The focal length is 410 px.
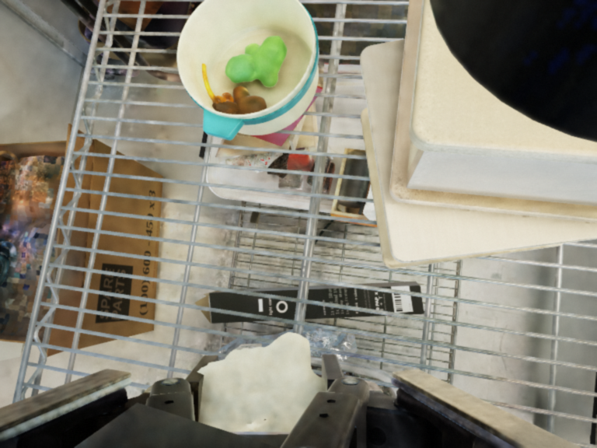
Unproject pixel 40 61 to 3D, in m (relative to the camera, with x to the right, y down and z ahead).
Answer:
(-0.720, -0.455, 1.133)

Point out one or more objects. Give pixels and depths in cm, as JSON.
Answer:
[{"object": "green toy", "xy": [253, 63], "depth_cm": 38.1}, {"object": "wooden box", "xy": [457, 239], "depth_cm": 25.2}]

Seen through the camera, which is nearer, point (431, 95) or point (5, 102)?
point (431, 95)

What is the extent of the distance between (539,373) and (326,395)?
1.083 metres

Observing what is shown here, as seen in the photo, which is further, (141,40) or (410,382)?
(141,40)

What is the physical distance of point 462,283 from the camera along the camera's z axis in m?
1.028

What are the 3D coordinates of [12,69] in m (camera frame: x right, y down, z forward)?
(-0.741, -0.399, 1.049)

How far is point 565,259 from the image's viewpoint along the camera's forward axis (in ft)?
3.276

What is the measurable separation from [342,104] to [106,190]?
547 millimetres

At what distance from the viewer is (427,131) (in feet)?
0.500

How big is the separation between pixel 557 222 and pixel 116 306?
3.131 ft

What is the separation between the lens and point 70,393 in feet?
0.361

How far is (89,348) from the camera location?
3.800 ft

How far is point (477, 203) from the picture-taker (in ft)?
0.796

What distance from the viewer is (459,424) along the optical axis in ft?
0.320

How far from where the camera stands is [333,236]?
1.096 meters

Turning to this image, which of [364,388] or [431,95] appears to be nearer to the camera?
[364,388]

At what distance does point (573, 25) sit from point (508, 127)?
14.6cm
